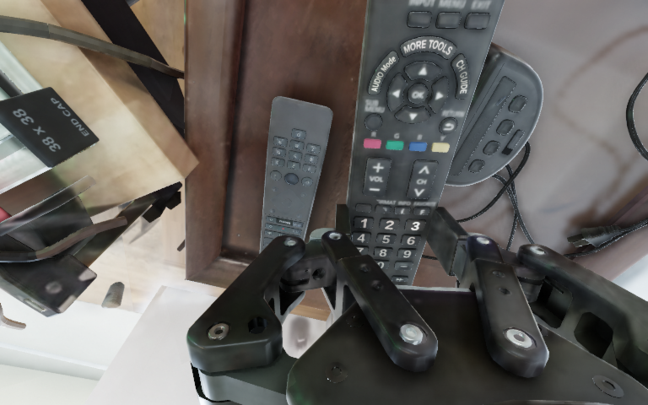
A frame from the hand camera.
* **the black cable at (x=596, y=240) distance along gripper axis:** 9cm
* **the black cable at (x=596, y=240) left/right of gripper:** Right
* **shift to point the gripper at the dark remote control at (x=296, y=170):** Left: 6cm, up: 1cm
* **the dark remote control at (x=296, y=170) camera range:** 24cm
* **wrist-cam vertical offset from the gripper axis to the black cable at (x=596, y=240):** Down: 6cm
